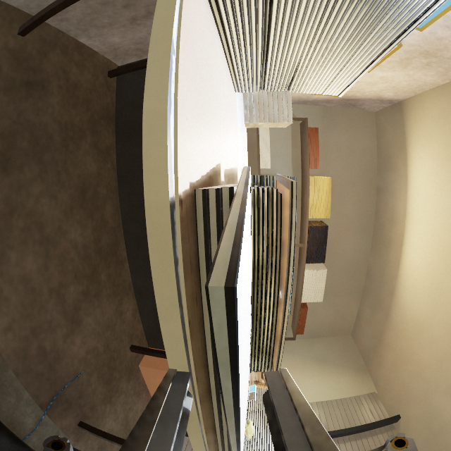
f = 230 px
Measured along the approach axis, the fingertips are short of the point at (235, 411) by 0.02 meters.
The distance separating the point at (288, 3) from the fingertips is 0.45 meters.
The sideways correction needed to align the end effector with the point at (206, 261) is 0.02 meters to the left.
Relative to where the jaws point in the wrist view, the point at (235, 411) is 0.04 meters down.
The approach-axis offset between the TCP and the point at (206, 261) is 0.11 meters.
